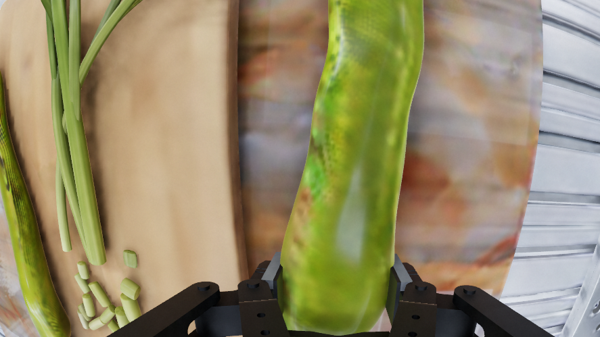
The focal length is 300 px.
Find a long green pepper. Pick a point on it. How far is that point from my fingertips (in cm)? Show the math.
Where the fingertips would meet: at (336, 274), depth ~ 14.9 cm
Long green pepper: at (365, 75), depth ~ 11.3 cm
Ahead = object depth - fingertip depth = 11.3 - 14.9 = -3.6 cm
Right of the fingertips ~ 1.0 cm
Down from the fingertips ~ -8.8 cm
Straight-line distance = sqrt(ahead**2 + right**2 + down**2) = sqrt((-3.6)**2 + 1.0**2 + (-8.8)**2) = 9.6 cm
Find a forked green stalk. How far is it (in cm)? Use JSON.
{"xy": [113, 8], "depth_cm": 11.6}
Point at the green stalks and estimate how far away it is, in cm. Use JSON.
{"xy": [63, 44], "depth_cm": 11.2}
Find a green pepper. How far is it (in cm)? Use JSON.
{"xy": [28, 270], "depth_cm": 14.4}
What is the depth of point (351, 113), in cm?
11.6
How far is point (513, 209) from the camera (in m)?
0.166
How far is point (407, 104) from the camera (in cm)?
11.9
